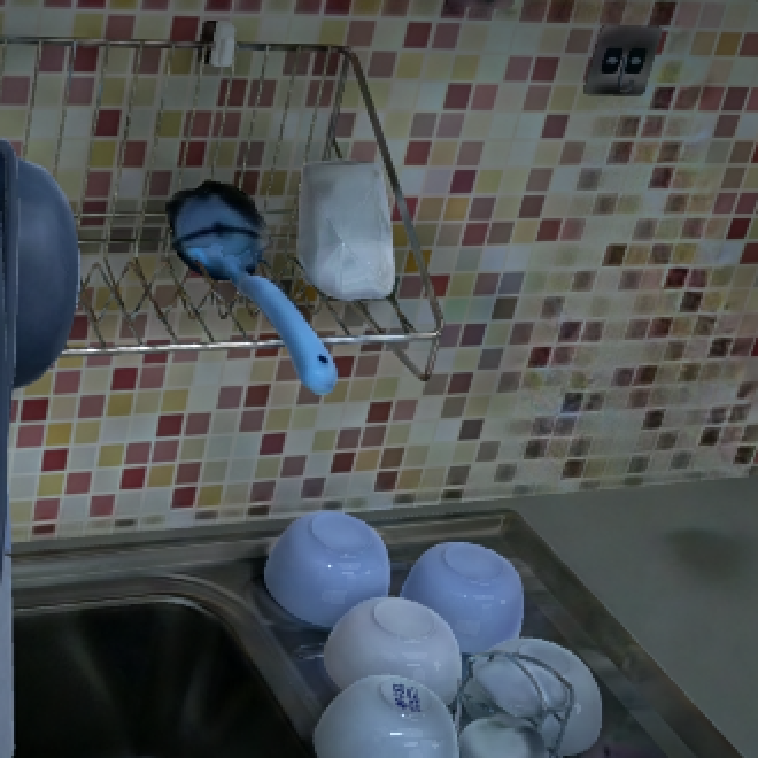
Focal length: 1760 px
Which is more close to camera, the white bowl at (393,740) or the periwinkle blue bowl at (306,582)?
It's the white bowl.

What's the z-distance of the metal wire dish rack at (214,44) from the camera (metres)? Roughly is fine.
Maybe 1.3 metres.

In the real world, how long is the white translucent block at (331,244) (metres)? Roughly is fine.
around 0.1 metres

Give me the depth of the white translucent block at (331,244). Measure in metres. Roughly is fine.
1.3 metres from the camera.

